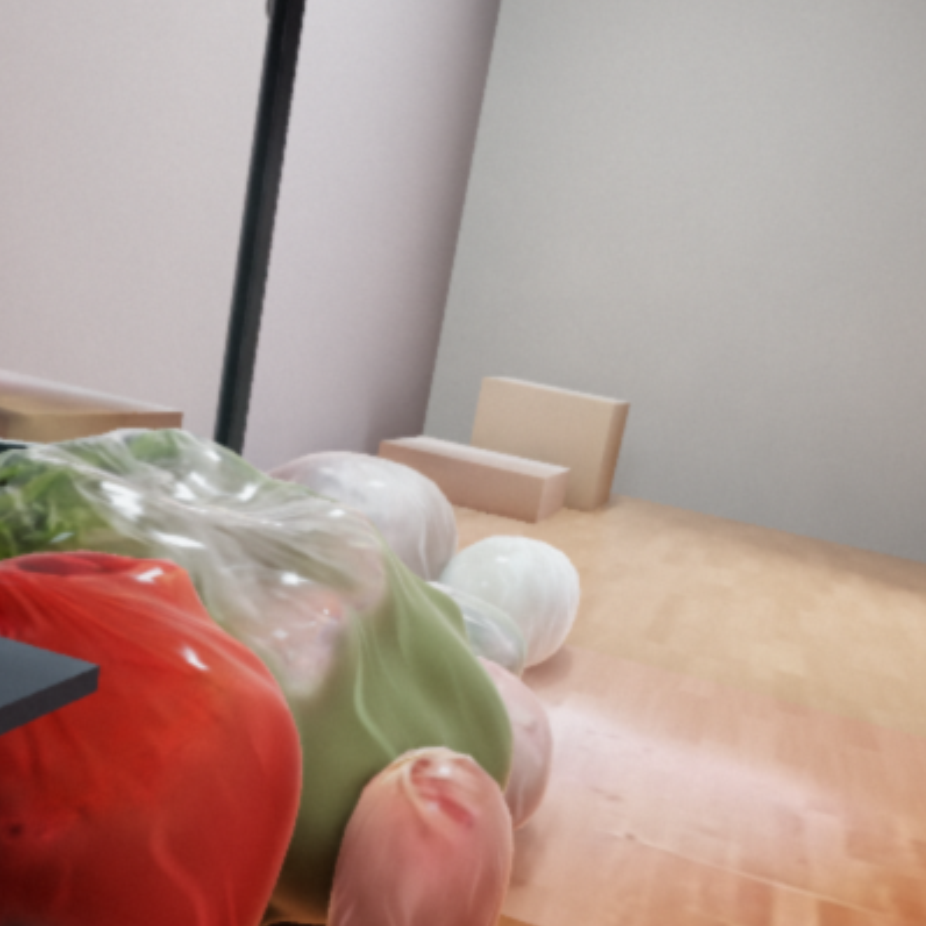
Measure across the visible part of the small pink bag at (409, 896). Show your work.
Physical size ≈ 14.0 cm
Endpoints: (332, 877), (497, 918)
Apparent size = √((497 - 332)² + (918 - 877)²) = 170 px
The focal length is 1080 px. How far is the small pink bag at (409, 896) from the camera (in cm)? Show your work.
Distance from the camera = focal length · physical size / apparent size = 1080 · 14.0 / 170 = 88.9 cm
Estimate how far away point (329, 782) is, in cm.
92.0
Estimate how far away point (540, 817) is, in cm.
146.4
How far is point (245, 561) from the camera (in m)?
0.993
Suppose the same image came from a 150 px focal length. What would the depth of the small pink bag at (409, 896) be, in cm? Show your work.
Distance from the camera = focal length · physical size / apparent size = 150 · 14.0 / 170 = 12.4 cm
